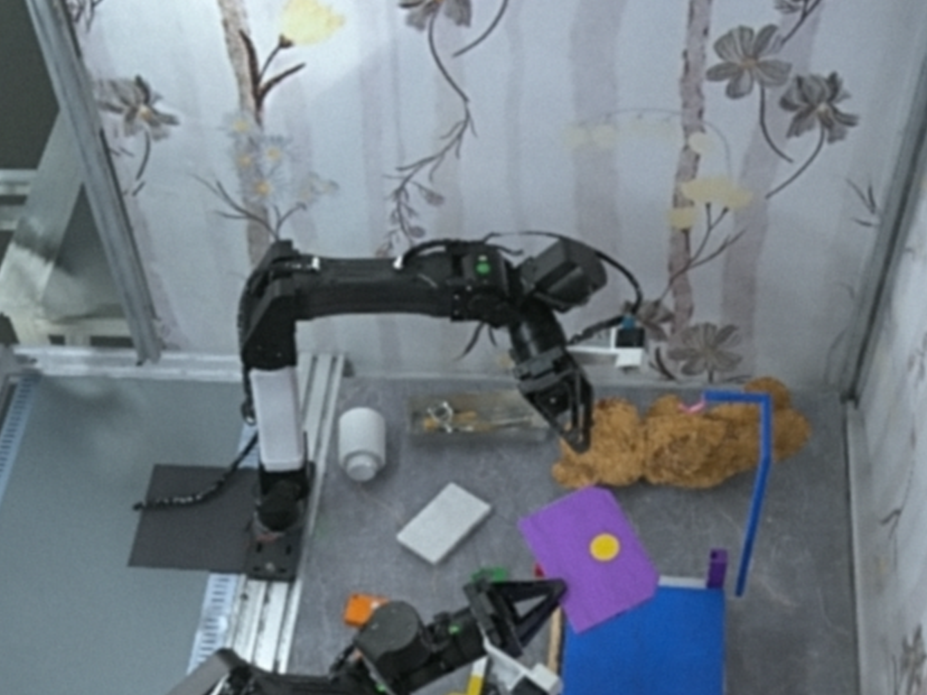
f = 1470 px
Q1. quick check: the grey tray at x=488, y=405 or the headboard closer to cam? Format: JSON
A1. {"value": "headboard"}

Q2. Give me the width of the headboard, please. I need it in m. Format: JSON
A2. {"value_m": 0.10}

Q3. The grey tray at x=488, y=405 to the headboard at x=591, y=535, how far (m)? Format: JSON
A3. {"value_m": 0.55}

